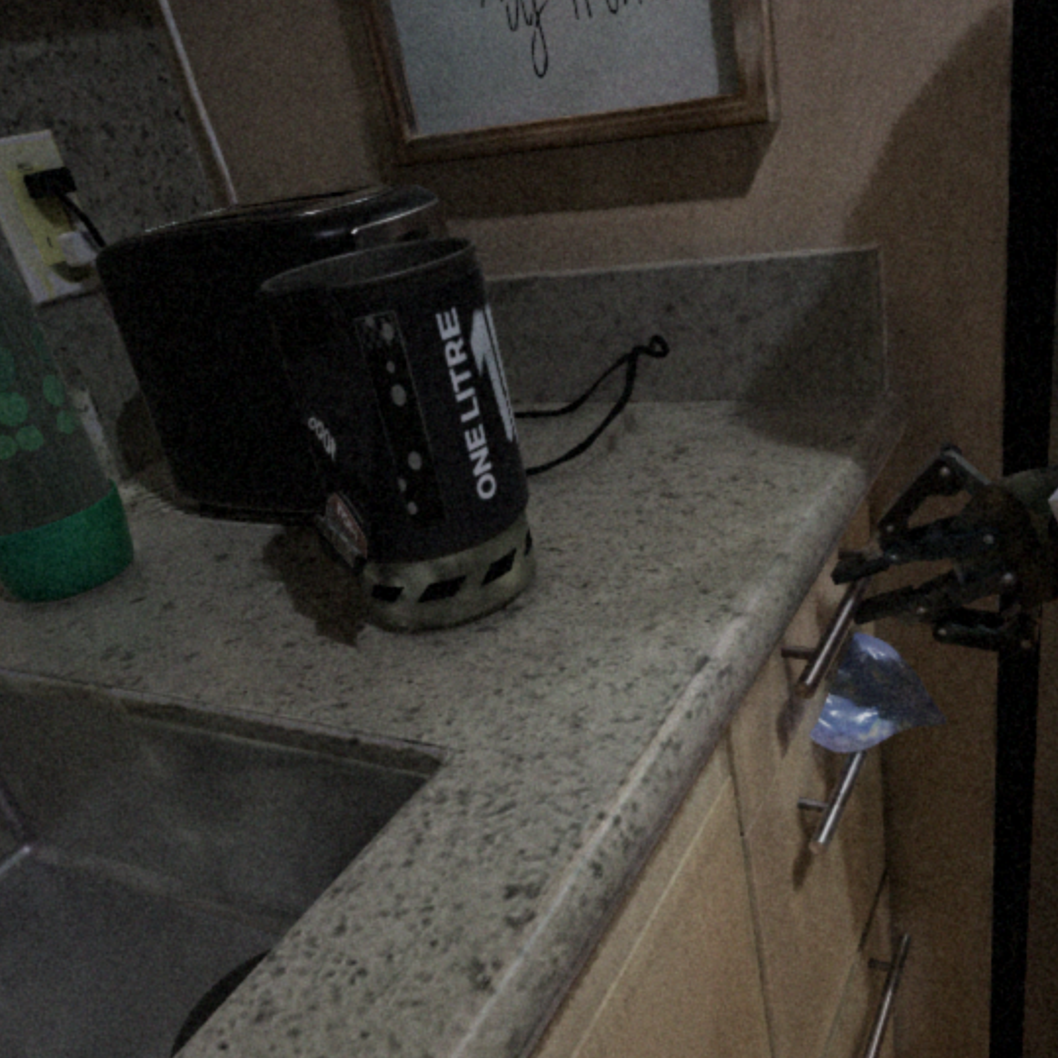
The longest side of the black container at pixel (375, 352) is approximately twenty centimetres.
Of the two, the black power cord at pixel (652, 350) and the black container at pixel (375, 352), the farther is the black power cord.
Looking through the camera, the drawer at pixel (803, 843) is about seventy centimetres away.
